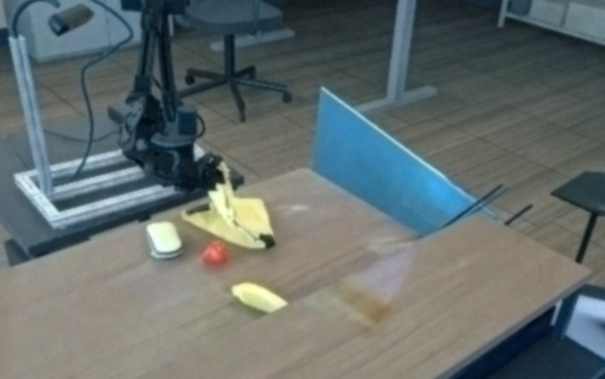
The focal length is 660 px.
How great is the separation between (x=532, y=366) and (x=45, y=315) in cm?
72.0

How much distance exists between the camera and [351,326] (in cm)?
81.9

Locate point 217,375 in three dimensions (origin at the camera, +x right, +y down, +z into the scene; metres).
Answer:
(-0.096, 0.212, 0.735)

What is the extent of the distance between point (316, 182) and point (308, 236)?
20.7 centimetres

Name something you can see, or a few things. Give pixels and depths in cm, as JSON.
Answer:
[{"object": "yellow cloth", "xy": [227, 210], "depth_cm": 112.4}]

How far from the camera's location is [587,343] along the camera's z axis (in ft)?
3.27

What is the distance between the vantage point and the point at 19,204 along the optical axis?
1.30 m

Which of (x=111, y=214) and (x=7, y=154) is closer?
(x=111, y=214)

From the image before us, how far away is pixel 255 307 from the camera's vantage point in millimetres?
1001

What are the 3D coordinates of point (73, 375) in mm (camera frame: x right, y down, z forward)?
(-301, 247, 860)

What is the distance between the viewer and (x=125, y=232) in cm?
116.7

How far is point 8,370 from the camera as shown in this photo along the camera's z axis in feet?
2.84

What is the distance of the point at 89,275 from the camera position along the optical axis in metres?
1.05

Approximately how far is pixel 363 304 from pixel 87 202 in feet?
2.27

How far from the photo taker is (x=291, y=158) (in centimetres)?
313.0

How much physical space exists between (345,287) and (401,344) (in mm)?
128
